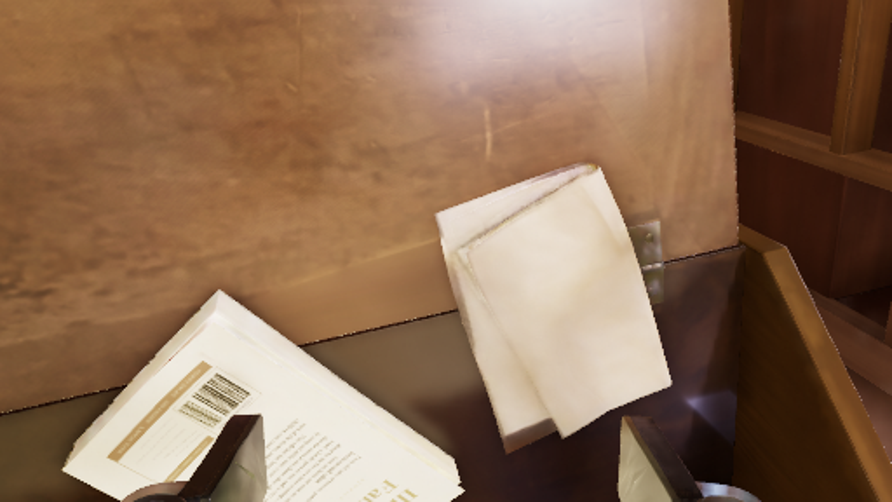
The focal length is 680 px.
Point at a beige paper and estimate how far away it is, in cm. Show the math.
Location: (532, 333)
Endpoints: (467, 335), (642, 276)
Span in the image = √((642 - 467)² + (335 - 276)²) = 185 px
True span ≈ 11.8 cm
Distance = focal length × true span / span in the image = 680 × 11.8 / 185 = 43.4 cm
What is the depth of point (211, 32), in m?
0.357
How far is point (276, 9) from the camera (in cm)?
36.1
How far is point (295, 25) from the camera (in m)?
0.365
